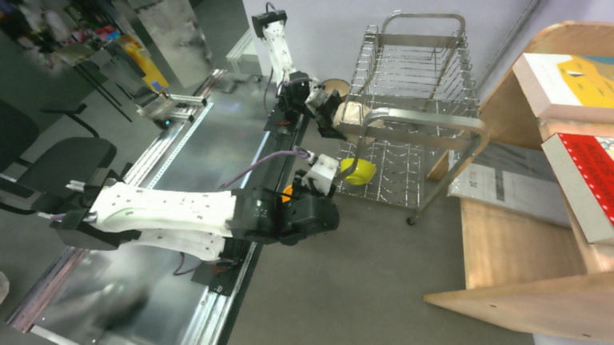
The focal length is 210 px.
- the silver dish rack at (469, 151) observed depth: 36.9 cm
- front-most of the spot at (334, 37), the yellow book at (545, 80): the yellow book at (545, 80)
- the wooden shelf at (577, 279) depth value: 21.5 cm
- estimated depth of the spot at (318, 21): 88.0 cm
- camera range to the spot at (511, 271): 38.6 cm
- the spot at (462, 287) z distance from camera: 56.0 cm
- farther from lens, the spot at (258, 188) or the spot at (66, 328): the spot at (66, 328)
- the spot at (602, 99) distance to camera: 27.7 cm
